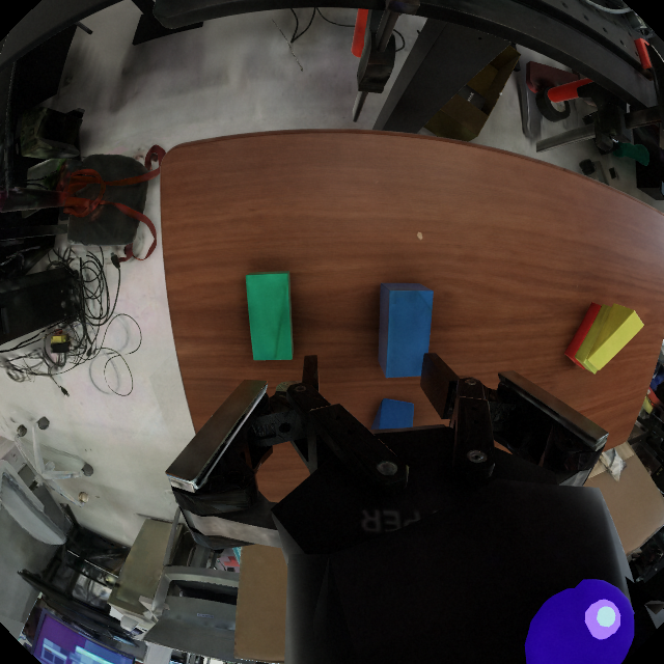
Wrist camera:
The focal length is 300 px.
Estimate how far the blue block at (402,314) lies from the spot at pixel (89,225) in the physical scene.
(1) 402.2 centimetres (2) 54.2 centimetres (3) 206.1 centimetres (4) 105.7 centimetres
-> (4)
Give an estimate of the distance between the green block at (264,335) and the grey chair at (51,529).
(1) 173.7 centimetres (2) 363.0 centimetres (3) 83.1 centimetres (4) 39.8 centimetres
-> (1)
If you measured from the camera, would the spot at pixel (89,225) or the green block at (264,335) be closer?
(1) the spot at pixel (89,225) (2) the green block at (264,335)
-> (2)
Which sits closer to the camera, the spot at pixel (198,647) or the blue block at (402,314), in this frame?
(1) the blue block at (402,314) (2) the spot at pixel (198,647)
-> (1)
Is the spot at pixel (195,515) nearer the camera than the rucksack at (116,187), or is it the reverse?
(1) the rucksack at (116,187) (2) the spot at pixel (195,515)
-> (2)
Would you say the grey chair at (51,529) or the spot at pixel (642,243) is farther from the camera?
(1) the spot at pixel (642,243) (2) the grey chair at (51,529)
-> (2)
